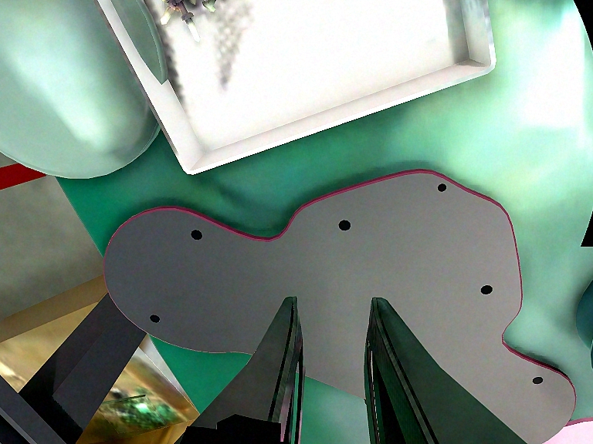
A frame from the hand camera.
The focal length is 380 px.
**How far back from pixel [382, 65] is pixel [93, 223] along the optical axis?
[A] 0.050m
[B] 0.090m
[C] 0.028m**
[A] 0.050m

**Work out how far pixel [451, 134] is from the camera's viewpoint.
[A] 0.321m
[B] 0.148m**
[B] 0.148m

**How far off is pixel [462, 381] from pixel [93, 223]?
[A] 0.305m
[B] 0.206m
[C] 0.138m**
[B] 0.206m

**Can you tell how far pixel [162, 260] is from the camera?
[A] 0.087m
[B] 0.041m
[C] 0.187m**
[C] 0.187m

